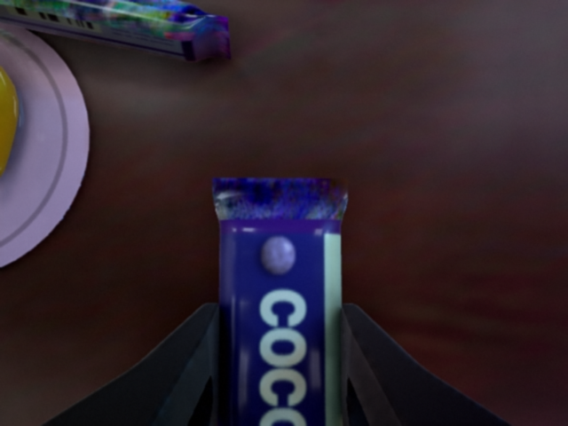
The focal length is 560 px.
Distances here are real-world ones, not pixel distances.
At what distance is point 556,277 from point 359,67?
82mm

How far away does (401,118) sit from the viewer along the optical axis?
0.16 m

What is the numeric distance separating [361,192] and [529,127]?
0.05 m

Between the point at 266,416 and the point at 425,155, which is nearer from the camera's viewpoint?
the point at 266,416

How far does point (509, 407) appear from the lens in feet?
0.50

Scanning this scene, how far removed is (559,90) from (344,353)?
4.37 inches

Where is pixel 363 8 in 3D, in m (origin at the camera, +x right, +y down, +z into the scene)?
(0.024, -0.061, 0.168)

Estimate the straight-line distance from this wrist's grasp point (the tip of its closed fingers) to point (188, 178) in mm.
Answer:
63

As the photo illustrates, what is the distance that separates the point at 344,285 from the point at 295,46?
0.235 ft

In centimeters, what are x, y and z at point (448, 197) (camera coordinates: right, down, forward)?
(4.7, -0.4, 16.0)

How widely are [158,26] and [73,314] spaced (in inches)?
3.21

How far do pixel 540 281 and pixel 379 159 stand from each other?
0.186 ft

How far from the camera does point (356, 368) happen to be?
0.09 meters

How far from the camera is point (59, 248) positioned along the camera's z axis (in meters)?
0.16

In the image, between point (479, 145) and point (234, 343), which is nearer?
point (234, 343)

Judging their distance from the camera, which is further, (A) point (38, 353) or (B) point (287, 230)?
(A) point (38, 353)

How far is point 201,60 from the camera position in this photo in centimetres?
16.5

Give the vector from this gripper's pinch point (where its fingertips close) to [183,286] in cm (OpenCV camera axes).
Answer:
(-2.7, -0.3, 4.2)

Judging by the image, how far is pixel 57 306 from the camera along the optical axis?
15.6 centimetres

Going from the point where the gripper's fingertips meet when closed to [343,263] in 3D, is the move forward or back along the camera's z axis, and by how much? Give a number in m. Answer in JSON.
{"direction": "forward", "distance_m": 0.043}

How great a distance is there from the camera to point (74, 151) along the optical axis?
16.0 cm

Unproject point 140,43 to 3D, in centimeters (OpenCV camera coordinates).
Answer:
(-3.9, -4.6, 15.3)

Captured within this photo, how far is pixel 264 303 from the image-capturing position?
109mm

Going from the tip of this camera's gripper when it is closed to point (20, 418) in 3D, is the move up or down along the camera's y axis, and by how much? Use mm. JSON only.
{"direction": "down", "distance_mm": 32}

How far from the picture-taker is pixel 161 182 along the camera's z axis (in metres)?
0.16
